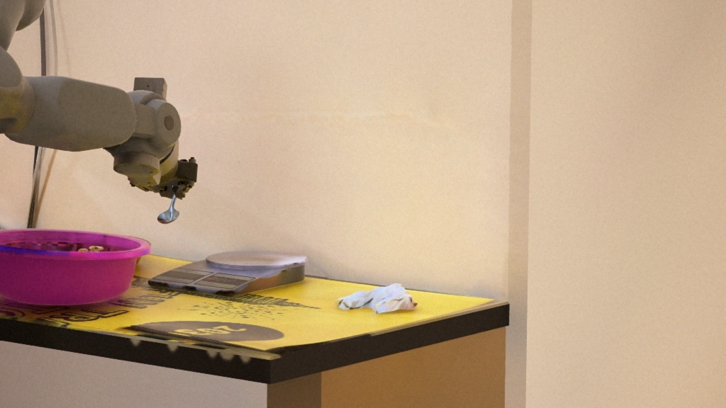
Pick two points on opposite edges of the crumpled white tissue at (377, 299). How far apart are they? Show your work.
True size ≈ 11.0 cm
Edge pixels: (335, 305), (411, 295)
Size in pixels = √((411 − 335)² + (305 − 295)²) = 77 px
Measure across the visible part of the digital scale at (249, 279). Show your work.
True size ≈ 22.9 cm
Edge pixels: (148, 281), (304, 267)
Size in pixels = √((304 − 148)² + (281 − 267)²) = 157 px
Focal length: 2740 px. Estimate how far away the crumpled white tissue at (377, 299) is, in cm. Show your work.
Distance = focal length × true size / size in pixels = 2740 × 11.0 / 77 = 391.4 cm
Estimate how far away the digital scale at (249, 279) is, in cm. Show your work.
Distance = focal length × true size / size in pixels = 2740 × 22.9 / 157 = 399.7 cm
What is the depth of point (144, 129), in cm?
339.0
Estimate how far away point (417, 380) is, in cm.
368.7
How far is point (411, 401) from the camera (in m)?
3.679
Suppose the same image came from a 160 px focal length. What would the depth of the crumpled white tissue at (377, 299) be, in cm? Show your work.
Distance = focal length × true size / size in pixels = 160 × 11.0 / 77 = 22.9 cm
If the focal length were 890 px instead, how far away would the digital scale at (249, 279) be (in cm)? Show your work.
Distance = focal length × true size / size in pixels = 890 × 22.9 / 157 = 129.8 cm
